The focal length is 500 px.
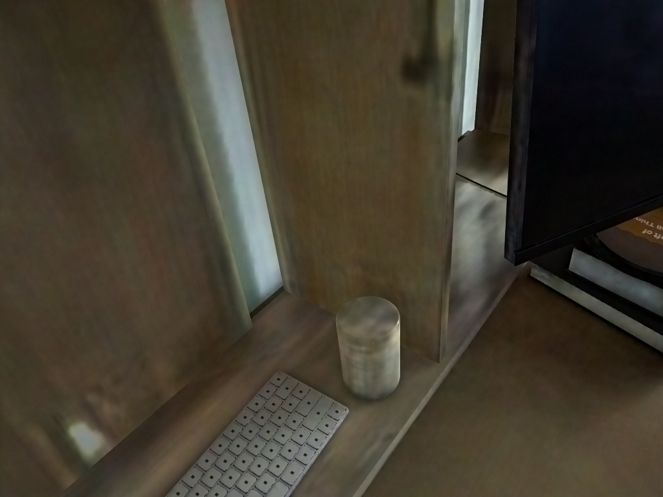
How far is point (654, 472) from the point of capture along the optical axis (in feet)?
1.55

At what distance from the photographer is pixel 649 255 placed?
0.61 metres

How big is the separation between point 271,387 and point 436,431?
0.18 m

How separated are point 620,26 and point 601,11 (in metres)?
0.03

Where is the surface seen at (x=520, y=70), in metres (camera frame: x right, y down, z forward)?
(0.150, -0.140, 0.398)

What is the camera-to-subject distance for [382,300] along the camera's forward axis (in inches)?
20.89

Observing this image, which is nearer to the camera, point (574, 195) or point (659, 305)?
point (574, 195)

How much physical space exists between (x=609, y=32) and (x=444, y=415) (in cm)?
39.3

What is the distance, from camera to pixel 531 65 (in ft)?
1.28

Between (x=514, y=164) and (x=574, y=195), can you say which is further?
(x=574, y=195)

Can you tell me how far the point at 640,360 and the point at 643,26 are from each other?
36.2 cm

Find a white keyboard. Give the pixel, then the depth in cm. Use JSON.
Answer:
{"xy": [252, 459], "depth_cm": 49.3}

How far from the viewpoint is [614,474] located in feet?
1.56

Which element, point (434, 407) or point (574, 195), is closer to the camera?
point (574, 195)

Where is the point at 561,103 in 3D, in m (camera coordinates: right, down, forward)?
(0.192, -0.121, 0.420)

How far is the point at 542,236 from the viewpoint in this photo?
486 mm

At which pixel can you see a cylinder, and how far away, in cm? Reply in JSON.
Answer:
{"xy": [359, 342], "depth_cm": 49.2}

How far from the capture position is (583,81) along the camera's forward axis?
16.50 inches

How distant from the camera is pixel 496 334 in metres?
0.63
